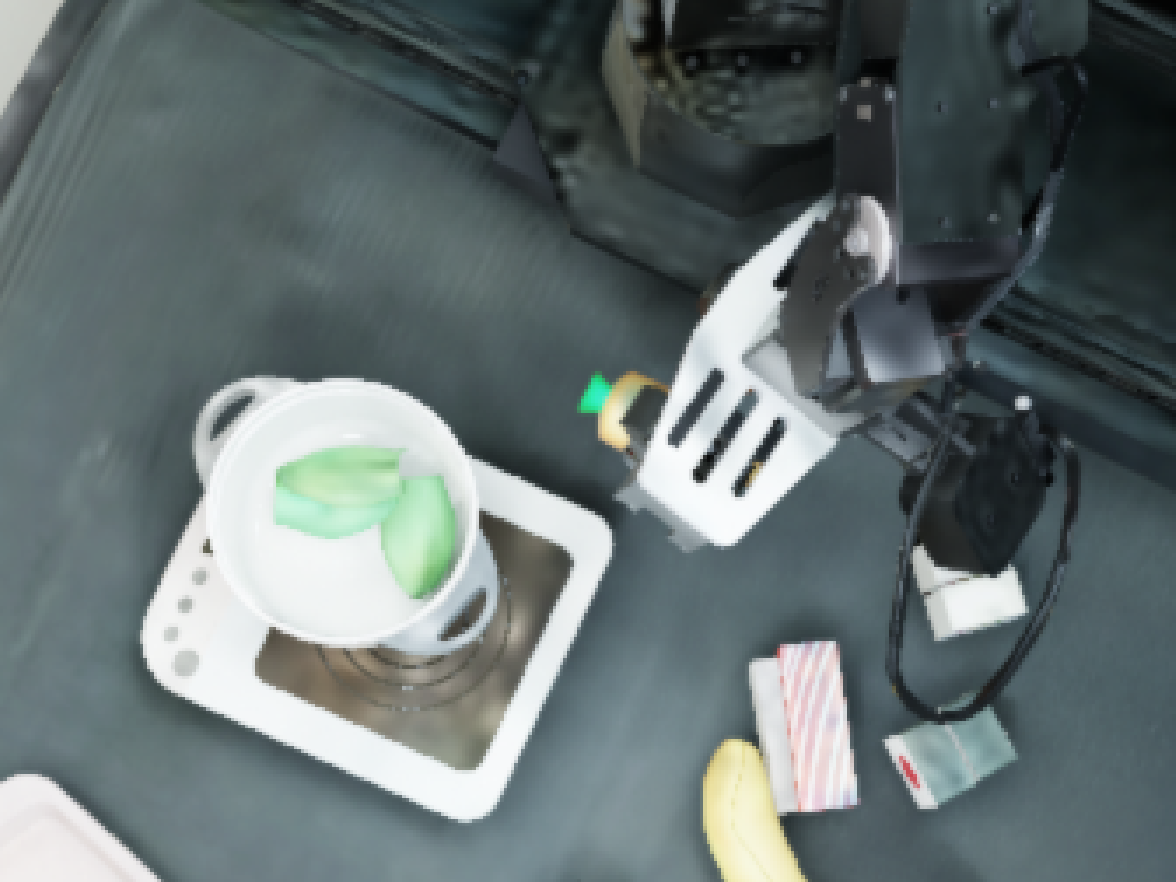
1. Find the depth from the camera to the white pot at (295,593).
About 79.8 cm.
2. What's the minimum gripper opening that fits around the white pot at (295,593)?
About 11.5 cm.
